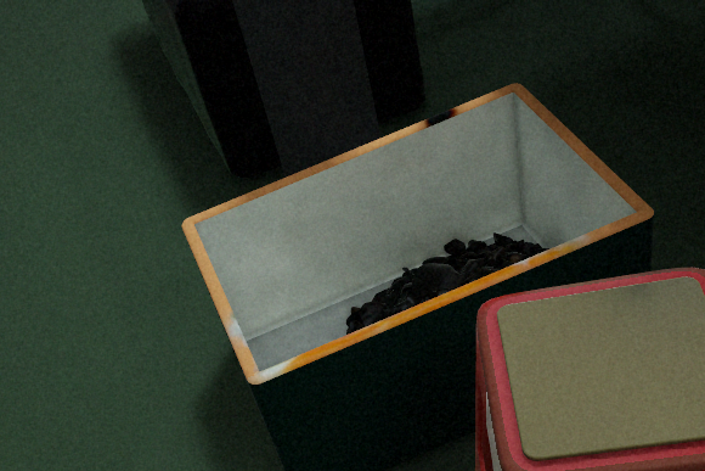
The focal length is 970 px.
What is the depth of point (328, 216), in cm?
172.7
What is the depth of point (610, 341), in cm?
108.4
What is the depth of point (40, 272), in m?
2.189
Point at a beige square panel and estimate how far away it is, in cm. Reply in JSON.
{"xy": [594, 349], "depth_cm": 108.2}
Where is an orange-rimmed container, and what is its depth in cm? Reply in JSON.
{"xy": [344, 377], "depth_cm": 141.8}
